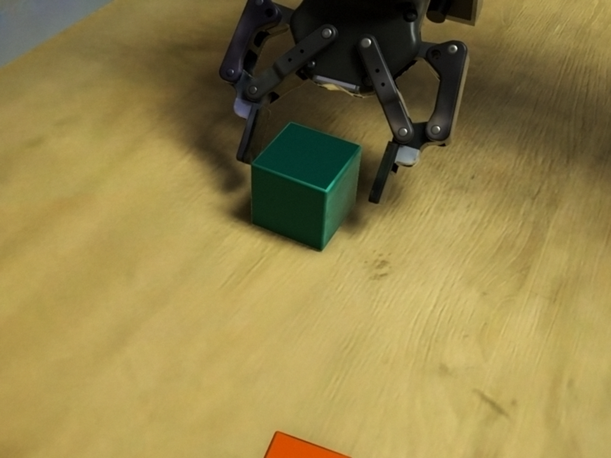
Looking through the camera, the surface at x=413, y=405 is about 0.374 m away.
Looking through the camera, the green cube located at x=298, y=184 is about 0.422 m away.
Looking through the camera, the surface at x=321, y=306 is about 0.419 m away.
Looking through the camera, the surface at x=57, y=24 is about 1.132 m away.
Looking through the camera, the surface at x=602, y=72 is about 0.617 m away.
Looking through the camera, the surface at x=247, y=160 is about 0.462 m away.
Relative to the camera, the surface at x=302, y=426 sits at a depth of 0.363 m.
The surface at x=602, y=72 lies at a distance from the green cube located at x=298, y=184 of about 0.339 m.
